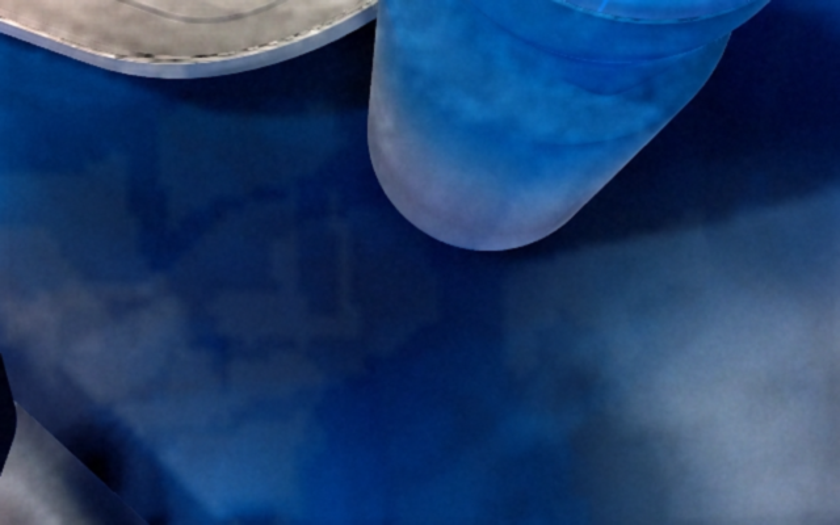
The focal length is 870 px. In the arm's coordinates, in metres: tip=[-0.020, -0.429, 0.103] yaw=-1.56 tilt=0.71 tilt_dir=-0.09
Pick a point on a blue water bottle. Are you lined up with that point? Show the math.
Blue water bottle: at (555, 82)
Spot straight below the gripper: (378, 434)
Gap right in the picture ~ 0.027 m
Gap up in the picture ~ 0.061 m
Picture right, in the arm's axes = (cos(yaw), sin(yaw)) = (cos(-1.56), sin(-1.56)) = (0.011, -1.000)
Picture up, in the arm's axes = (-sin(yaw), cos(yaw)) = (1.000, 0.011)
Move = gap right * picture right + gap up * picture up = 0.027 * (0.011, -1.000) + 0.061 * (1.000, 0.011) = (0.061, -0.026) m
Goal = tip + move = (-0.020, -0.429) + (0.061, -0.026) = (0.041, -0.455) m
Distance to move = sqrt(0.061**2 + (-0.026)**2) = 0.066 m
Lined up (within 0.02 m)? 0.066 >= 0.02, so no
